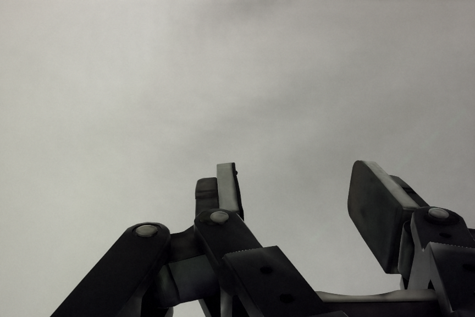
left or right to line up w/ pixel (22, 168)?
Answer: left
How much left-right adjustment before the fingers are lined up with pixel (307, 147)?
Answer: right 2.8 in
How far away along the pointing direction is pixel (307, 147) from the gripper fingertips?
Answer: roughly 10.2 in
